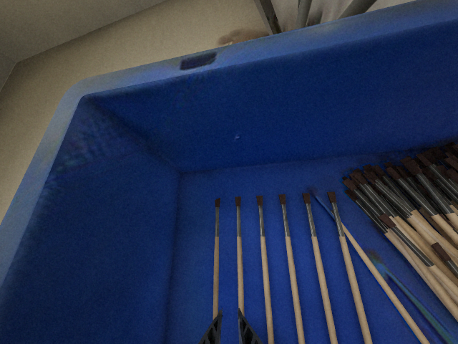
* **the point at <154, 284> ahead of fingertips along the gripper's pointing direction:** 2 cm.
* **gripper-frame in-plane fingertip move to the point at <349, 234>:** 11 cm right; 4 cm up.
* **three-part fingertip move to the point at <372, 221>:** 13 cm right; 5 cm up; 3 cm forward.
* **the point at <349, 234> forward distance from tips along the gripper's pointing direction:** 3 cm.
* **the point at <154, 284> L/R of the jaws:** Left.
